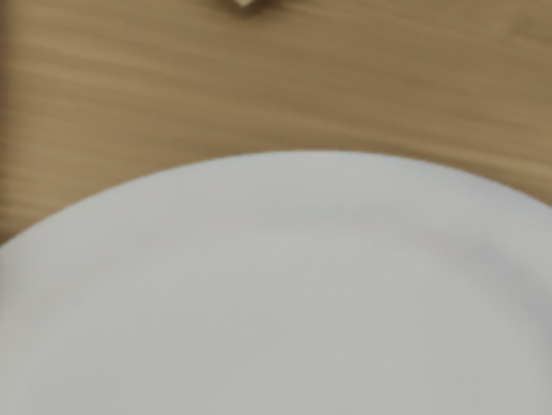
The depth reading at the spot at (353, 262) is 1.49 m.
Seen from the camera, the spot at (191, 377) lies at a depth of 1.47 m.
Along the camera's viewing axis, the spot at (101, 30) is 1.56 m out.
